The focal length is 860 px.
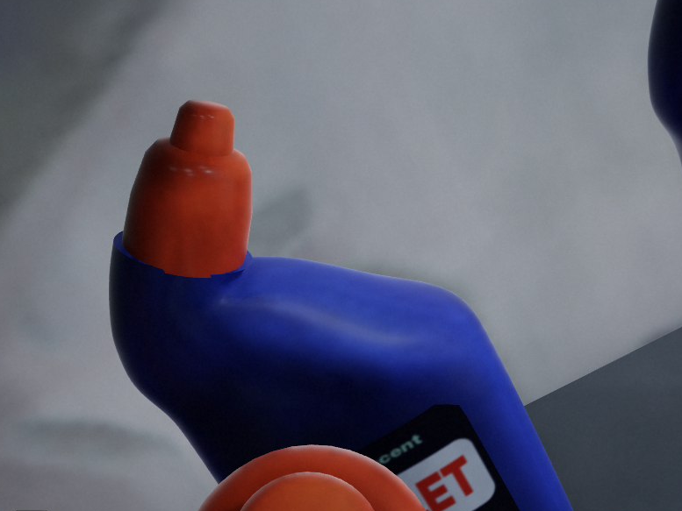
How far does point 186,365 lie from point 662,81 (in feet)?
0.460

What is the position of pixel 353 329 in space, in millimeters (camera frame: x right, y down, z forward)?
(3, 19, 227)

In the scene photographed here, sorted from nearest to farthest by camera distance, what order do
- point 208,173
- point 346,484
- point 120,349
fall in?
point 346,484
point 208,173
point 120,349

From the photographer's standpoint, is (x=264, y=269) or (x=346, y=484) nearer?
(x=346, y=484)

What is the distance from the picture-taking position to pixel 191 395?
22.5 centimetres

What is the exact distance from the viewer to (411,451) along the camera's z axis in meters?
0.237

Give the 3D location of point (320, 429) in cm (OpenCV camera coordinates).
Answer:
(-0.5, 4.6, 22.9)

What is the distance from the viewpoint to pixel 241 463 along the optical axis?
0.766 ft

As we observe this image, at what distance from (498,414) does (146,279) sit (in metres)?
0.106

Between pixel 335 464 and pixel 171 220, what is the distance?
130 millimetres

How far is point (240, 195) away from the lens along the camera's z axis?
21.4 centimetres

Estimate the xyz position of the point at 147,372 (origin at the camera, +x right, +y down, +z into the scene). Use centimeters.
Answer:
(-5.1, 3.1, 22.6)

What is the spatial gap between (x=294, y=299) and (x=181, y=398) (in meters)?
0.039

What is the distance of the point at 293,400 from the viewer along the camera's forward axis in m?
0.225

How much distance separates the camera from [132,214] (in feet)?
0.704

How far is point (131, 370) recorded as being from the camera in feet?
0.752

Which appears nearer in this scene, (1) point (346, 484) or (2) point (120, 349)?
(1) point (346, 484)

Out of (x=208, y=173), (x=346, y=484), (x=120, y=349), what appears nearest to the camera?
(x=346, y=484)

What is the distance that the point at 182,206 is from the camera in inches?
8.16

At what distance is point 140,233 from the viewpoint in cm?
21.2

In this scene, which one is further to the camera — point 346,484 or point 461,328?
point 461,328
